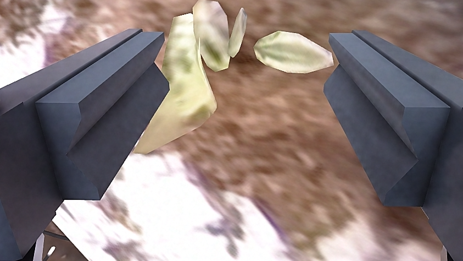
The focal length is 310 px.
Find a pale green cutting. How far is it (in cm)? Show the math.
Position in the image: (215, 43)
Endpoints: (174, 139), (216, 1)
Span in the image = √((216 − 174)² + (139 − 1)²) = 144 px
True span ≈ 9.4 cm
Distance = focal length × true span ÷ span in the image = 310 × 9.4 ÷ 144 = 20.2 cm
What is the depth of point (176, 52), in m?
0.205
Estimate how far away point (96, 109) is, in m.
0.062
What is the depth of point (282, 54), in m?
0.173
